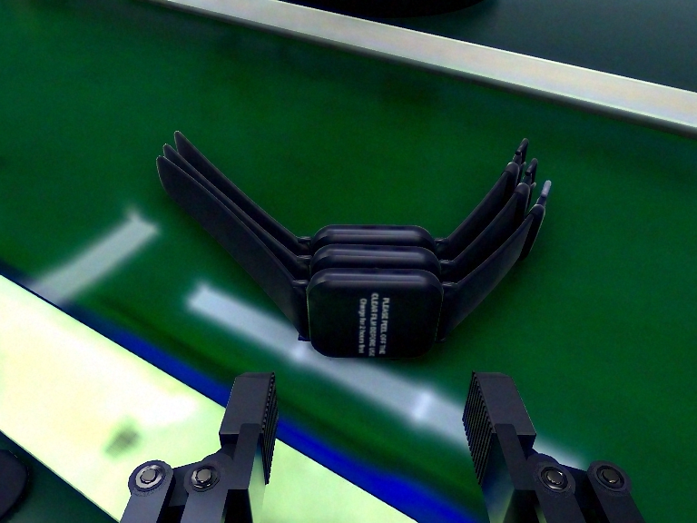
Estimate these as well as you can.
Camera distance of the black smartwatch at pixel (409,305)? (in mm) The black smartwatch at pixel (409,305) has a depth from the camera of 146 millimetres.
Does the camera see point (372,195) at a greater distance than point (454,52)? no
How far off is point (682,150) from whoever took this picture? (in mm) The depth of point (682,150) is 258 millimetres.
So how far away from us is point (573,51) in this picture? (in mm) Point (573,51) sits 339 millimetres from the camera.
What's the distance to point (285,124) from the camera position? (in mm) The z-distance from the camera to point (285,124) is 274 millimetres.
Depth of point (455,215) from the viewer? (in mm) The range from the camera to point (455,215) is 221 millimetres.
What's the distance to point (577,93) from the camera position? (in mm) Judging by eye, point (577,93) is 287 millimetres from the camera.
